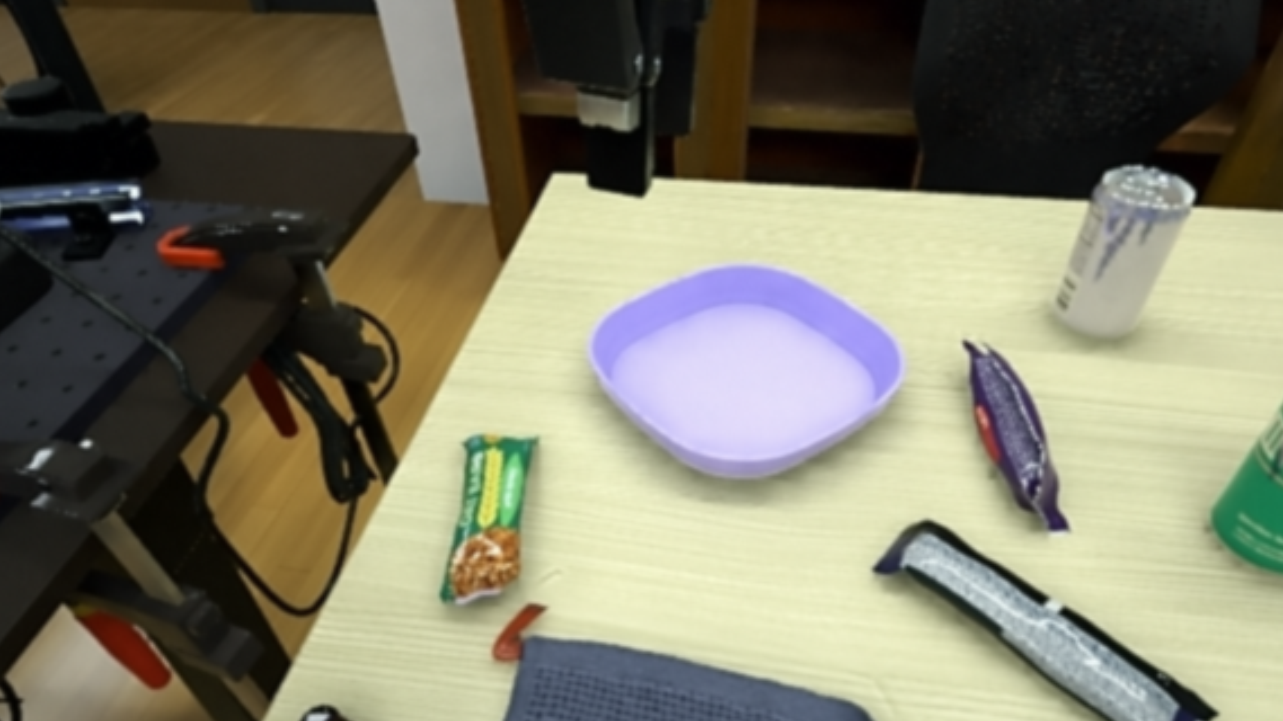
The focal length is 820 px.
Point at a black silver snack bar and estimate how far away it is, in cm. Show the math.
Pixel: (1078, 668)
Edges: (1029, 666), (1069, 608)
Size in pixels = √((1069 - 1029)² + (666 - 608)²) = 70 px
True size ≈ 3.4 cm
Depth = focal length × true size / size in pixels = 820 × 3.4 / 70 = 39.8 cm
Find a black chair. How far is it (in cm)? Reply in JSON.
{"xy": [1020, 161], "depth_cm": 124.0}
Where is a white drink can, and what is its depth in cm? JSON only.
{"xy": [1133, 210], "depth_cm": 51.4}
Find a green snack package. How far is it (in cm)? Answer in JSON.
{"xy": [485, 526], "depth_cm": 43.5}
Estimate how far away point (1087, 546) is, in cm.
44.8
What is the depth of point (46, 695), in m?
1.186
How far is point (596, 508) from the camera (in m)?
0.477
